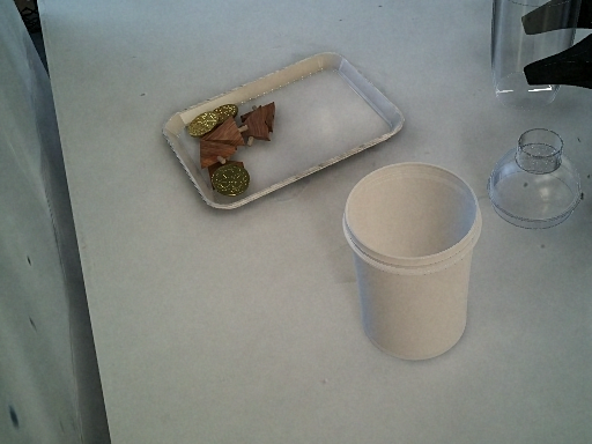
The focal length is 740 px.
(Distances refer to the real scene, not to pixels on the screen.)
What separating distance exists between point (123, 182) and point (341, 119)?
0.252 m

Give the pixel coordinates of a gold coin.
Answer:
(202, 125)

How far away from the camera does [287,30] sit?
38.22 inches

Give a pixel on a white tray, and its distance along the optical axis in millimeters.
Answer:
[335,95], 864 millimeters

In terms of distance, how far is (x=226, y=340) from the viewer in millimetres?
660

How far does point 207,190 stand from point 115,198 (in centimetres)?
10.5

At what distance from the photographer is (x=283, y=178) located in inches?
30.84

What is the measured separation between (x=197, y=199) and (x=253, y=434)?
279 mm

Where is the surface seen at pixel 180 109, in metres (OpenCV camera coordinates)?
(-0.138, -0.135, 0.889)

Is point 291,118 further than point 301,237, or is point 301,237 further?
point 291,118

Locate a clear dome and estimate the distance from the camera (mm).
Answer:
[530,189], 672 mm

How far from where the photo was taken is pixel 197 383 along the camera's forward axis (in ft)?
2.084

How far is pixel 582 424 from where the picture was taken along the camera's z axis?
0.567m

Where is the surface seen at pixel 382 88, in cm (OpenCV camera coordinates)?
(10.1, -15.6, 86.7)

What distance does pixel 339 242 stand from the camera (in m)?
0.719

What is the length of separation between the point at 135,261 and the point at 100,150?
0.184 meters

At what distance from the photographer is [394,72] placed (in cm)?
88.4

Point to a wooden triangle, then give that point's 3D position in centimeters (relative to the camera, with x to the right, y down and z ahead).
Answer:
(214, 155), at (-8.7, -7.1, 79.3)

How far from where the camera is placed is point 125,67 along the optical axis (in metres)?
0.962

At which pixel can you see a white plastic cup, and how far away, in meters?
[429,239], 0.634 meters

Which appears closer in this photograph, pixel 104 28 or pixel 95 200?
pixel 95 200
